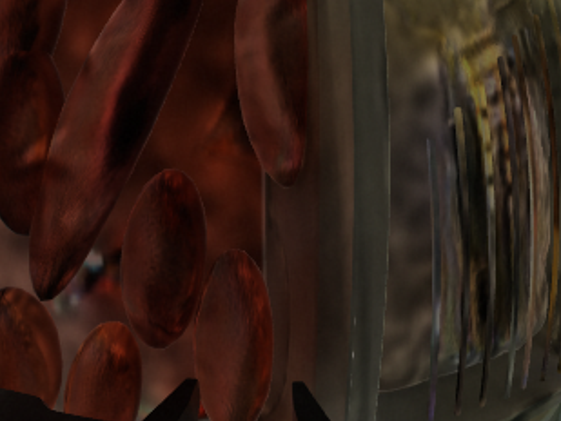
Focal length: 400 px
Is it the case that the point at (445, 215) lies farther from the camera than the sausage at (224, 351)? yes
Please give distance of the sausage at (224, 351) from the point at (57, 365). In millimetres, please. approx. 64 mm
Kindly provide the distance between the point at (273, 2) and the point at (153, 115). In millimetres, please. approx. 55 mm
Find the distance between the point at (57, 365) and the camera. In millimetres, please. approx. 125 mm
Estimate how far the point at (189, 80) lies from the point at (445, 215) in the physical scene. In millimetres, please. approx. 125 mm
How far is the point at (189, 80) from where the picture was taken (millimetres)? approx. 147 mm
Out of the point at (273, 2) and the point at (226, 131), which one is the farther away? the point at (226, 131)
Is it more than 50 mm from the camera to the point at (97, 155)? yes
